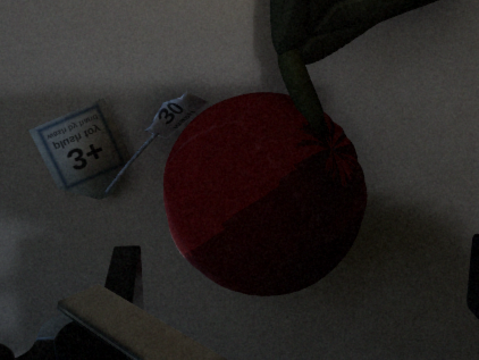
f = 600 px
Question: would 0.075 m of forward travel leave the gripper short of pixel x=65, y=124
Format: JSON
Answer: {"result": true}

Question: Would you say pixel x=7, y=326 is less than 0.35 m from the gripper's fingertips? Format: JSON
Answer: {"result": true}

Question: Right or left: which way to slide the gripper toward pixel x=65, y=124? Format: JSON
Answer: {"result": "left"}

